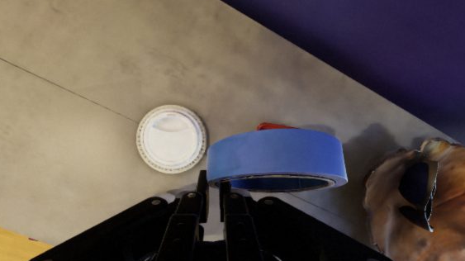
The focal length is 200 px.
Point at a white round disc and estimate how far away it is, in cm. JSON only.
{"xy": [145, 158], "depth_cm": 30.3}
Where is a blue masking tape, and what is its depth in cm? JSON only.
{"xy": [295, 149], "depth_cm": 10.6}
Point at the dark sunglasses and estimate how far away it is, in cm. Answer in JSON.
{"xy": [418, 188], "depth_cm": 31.4}
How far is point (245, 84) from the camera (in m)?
0.322
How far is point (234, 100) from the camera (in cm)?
32.2
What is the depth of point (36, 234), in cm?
30.1
